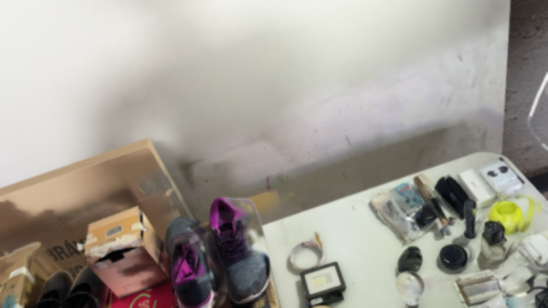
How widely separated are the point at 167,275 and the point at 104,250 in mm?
150

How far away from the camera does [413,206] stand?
116.5cm

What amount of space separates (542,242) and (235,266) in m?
0.629

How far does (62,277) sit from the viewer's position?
115.4cm

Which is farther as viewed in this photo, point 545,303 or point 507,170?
point 507,170

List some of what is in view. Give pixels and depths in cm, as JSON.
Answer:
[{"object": "small cardboard box", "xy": [128, 267], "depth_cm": 104.0}, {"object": "white light bulb", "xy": [407, 285], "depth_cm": 93.4}, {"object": "black floodlight", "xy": [324, 284], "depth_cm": 108.6}, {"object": "black case", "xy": [448, 197], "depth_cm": 116.8}]

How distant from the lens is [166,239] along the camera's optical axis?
1122 mm

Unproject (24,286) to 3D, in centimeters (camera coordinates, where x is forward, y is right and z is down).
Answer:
(110.9, -56.0, 29.7)

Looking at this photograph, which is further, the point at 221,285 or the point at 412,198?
the point at 412,198

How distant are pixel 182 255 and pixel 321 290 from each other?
1.014ft

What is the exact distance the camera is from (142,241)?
3.325 ft

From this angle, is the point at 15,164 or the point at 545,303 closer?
the point at 545,303

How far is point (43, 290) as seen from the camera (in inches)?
44.67

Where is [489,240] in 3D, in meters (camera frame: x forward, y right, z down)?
(1.016, 0.442, 0.179)

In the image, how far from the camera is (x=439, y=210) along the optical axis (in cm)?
111.5

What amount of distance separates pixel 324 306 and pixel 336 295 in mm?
40

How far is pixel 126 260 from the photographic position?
1026mm

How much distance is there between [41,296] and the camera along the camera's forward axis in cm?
111.2
